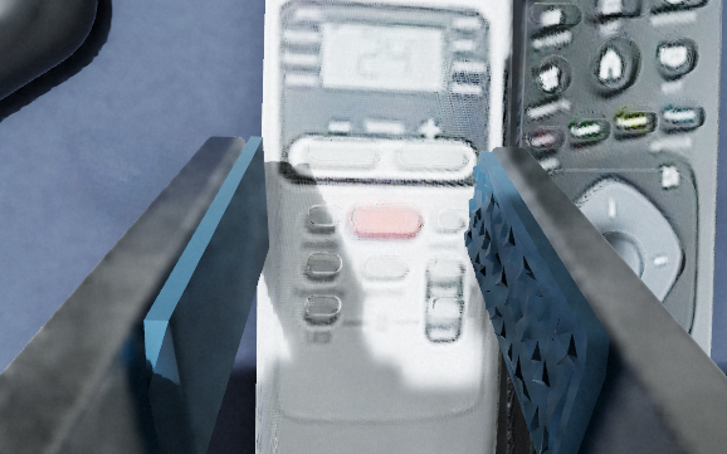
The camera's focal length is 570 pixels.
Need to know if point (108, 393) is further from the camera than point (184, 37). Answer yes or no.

No

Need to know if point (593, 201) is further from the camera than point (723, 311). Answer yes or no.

No

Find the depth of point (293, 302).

114 mm

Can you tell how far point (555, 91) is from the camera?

116 mm

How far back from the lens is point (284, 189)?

114 mm

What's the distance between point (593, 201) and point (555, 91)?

23 mm

